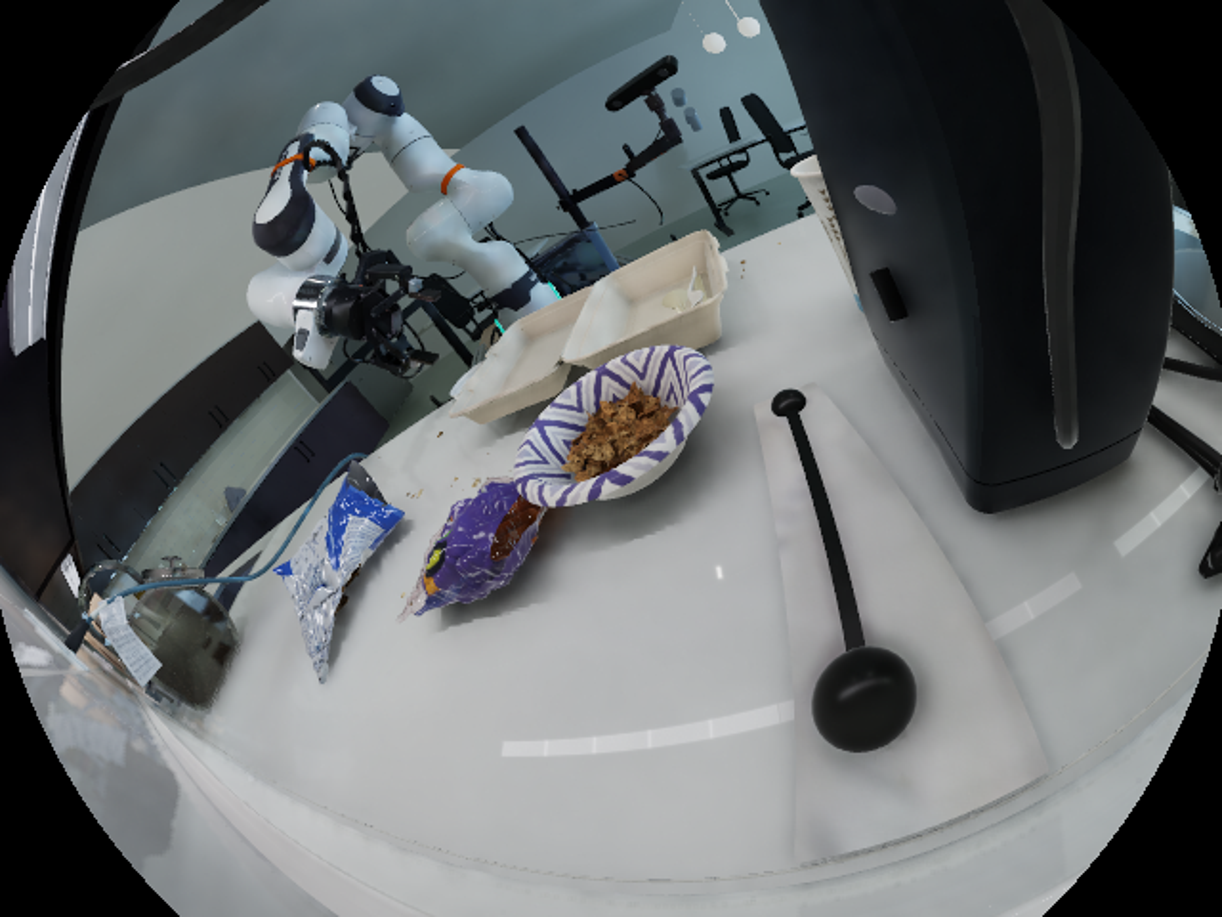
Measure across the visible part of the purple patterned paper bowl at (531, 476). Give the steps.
Real size ≈ 13.5 cm
Edge pixels: (519, 490), (711, 370)
Size in pixels = √((711 - 519)² + (490 - 370)²) = 226 px
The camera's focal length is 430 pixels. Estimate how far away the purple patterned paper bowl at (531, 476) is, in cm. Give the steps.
Depth = focal length · real size / size in pixels = 430 · 13.5 / 226 = 25.7 cm
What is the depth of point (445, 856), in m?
0.137
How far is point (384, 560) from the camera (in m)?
0.389
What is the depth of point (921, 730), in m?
0.096
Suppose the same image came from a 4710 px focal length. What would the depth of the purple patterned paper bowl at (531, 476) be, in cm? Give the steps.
Depth = focal length · real size / size in pixels = 4710 · 13.5 / 226 = 281.3 cm
